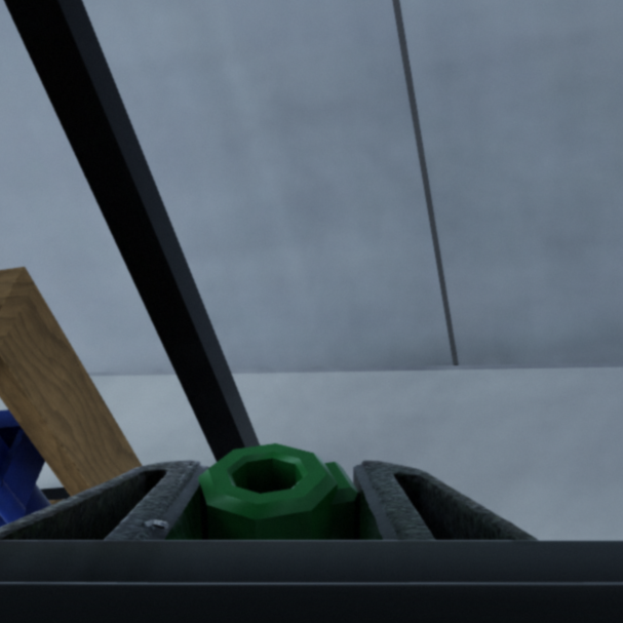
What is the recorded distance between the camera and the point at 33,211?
51.9 cm

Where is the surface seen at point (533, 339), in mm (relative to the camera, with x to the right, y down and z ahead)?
(145, 18, 501)

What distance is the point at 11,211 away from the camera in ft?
1.715

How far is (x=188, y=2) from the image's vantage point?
15.73 inches

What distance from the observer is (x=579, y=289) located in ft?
1.536

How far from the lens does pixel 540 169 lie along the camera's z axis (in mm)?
421

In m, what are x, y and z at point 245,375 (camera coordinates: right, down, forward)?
(-0.049, 0.048, 0.571)

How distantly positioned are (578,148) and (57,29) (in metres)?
0.284

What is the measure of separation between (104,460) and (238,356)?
29.0cm

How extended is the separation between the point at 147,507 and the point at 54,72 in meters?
0.192

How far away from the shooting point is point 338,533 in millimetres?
94

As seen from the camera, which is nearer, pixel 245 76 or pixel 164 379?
pixel 245 76

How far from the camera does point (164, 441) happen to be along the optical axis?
21.09 inches

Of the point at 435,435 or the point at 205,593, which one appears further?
the point at 435,435

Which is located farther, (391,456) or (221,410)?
(391,456)

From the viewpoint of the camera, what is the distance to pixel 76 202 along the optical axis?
50.5cm

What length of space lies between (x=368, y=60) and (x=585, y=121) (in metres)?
0.117
